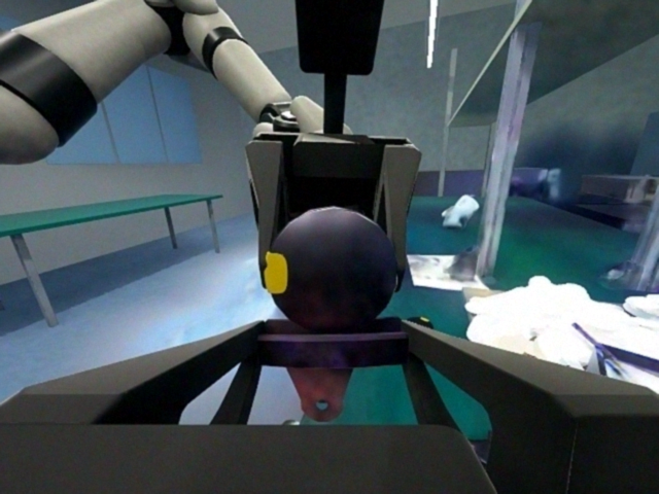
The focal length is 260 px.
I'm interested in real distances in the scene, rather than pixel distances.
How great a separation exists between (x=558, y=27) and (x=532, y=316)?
60.4 centimetres

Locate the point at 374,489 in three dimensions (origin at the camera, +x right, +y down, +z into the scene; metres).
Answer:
(0.005, 0.026, 0.028)

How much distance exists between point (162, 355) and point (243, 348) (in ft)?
0.100

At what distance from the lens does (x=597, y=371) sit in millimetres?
288

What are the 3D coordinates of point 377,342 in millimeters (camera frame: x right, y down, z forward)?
(18, 37, 99)

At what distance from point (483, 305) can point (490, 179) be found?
31.6 centimetres

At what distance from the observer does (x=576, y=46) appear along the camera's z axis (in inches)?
25.01

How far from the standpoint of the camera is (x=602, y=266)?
0.733m

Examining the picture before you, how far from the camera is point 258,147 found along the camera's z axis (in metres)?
0.135

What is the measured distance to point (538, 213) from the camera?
145.4 centimetres

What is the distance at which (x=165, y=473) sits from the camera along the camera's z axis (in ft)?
0.098

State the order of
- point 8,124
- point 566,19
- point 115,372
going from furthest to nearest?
1. point 566,19
2. point 8,124
3. point 115,372

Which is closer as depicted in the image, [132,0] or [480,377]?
[480,377]

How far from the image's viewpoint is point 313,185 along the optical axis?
0.179 m

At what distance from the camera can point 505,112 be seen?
22.49 inches

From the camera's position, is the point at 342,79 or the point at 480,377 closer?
the point at 480,377

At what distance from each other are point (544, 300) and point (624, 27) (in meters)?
0.619
